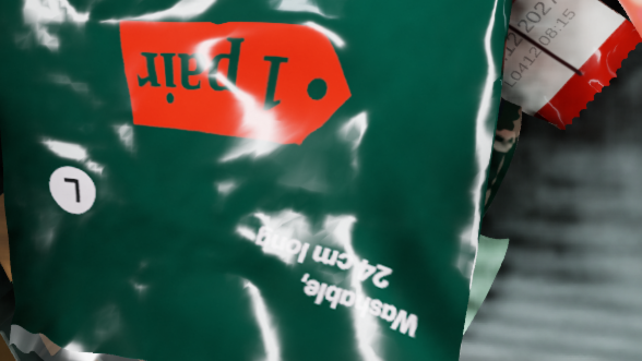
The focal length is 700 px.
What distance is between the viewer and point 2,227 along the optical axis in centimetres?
35.0

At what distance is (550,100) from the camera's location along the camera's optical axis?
16.3 cm

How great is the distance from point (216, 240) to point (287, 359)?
0.03 metres

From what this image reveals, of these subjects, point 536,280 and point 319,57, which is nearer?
point 319,57

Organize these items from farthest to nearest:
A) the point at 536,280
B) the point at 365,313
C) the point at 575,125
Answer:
1. the point at 536,280
2. the point at 575,125
3. the point at 365,313

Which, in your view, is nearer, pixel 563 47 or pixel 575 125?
pixel 563 47

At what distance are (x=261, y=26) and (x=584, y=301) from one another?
0.430ft

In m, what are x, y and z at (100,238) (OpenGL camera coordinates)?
(-0.060, -0.016, -0.191)

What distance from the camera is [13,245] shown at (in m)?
0.20

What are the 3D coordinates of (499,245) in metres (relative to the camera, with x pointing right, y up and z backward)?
(0.047, -0.017, -0.184)

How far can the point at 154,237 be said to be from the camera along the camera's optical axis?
182 mm

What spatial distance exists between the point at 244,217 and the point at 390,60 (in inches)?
2.01

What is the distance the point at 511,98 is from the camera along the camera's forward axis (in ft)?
0.55

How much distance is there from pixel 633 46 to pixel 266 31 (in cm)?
8.3

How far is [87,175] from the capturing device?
192 millimetres

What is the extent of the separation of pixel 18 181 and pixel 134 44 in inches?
2.29

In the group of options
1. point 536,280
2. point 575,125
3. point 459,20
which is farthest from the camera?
point 536,280

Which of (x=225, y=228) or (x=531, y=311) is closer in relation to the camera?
(x=225, y=228)

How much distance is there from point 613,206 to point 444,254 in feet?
0.25

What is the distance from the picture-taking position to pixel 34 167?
0.19 metres

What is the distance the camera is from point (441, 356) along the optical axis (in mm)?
145

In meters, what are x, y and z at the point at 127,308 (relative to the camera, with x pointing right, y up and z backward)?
(-0.051, -0.033, -0.184)

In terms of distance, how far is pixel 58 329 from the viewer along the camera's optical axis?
193 millimetres
